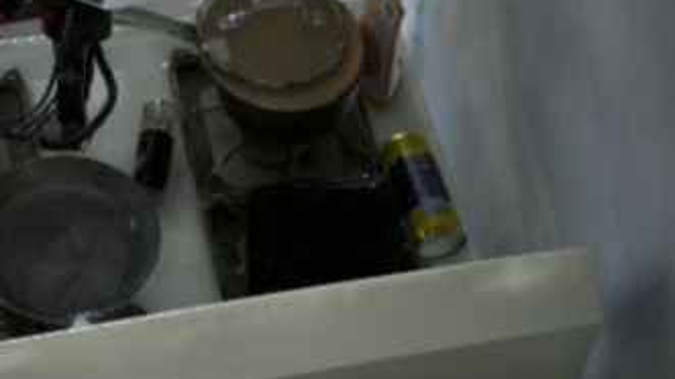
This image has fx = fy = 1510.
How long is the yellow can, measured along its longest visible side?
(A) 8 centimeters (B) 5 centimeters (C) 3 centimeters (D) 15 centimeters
(D)
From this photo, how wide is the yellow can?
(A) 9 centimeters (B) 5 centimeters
(B)
